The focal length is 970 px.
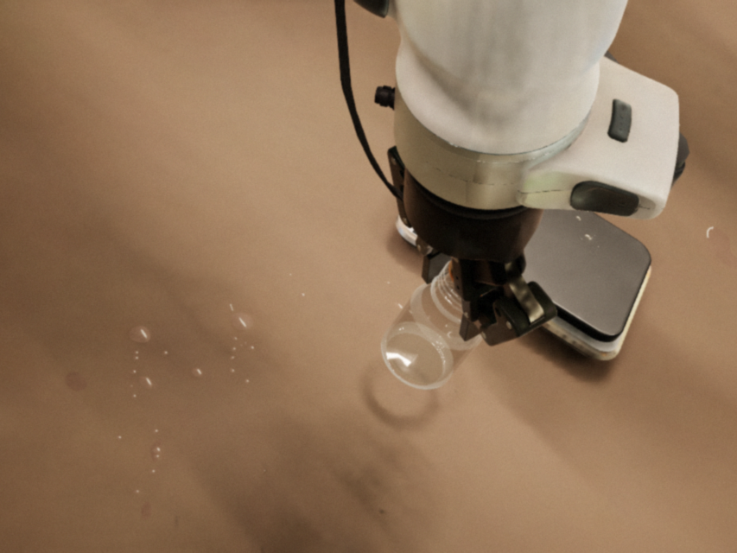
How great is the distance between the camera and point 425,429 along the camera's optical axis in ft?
2.199

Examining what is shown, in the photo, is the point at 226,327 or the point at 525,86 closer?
the point at 525,86

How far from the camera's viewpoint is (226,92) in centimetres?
83.3

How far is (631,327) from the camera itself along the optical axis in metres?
0.811

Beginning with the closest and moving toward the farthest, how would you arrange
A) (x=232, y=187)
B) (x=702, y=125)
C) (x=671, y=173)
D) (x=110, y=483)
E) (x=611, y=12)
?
(x=611, y=12) < (x=671, y=173) < (x=110, y=483) < (x=232, y=187) < (x=702, y=125)

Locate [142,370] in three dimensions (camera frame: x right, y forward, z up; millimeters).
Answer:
(-145, 625, -60)

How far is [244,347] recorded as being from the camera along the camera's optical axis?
2.177 ft

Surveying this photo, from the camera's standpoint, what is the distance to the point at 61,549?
0.534 meters

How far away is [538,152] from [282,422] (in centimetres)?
30.1

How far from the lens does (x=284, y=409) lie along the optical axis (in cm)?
64.2

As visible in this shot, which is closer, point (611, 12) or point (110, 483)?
point (611, 12)

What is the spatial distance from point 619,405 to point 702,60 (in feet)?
1.962

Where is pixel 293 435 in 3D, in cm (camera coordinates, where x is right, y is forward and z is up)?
(-4.9, 63.1, -10.3)

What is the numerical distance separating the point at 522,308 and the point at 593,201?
0.098m

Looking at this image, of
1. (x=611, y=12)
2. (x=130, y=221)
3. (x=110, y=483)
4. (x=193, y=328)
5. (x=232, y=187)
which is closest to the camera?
(x=611, y=12)

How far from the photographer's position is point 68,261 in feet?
2.169

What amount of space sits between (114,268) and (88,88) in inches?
7.33

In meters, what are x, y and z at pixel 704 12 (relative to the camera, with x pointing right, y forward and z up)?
(0.441, 1.266, 0.346)

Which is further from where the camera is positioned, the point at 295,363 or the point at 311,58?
the point at 311,58

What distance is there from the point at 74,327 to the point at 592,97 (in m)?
0.376

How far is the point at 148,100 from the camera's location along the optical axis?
79.2 centimetres

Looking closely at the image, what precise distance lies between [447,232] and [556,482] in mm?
274

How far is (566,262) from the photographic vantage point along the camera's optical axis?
2.576ft
